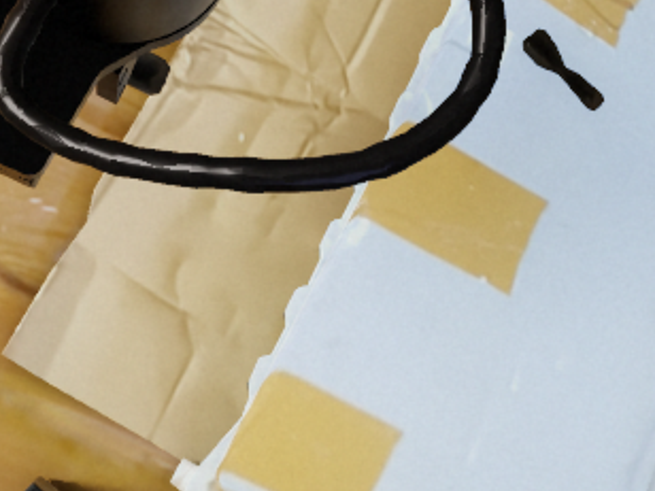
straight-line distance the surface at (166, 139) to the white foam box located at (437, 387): 184 mm
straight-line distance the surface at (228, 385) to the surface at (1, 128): 258 mm
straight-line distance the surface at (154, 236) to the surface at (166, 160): 291 mm
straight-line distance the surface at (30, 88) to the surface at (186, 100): 248 mm
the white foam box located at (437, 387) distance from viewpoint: 430 mm
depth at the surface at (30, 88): 252 mm
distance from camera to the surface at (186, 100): 498 mm
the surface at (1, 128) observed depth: 249 mm
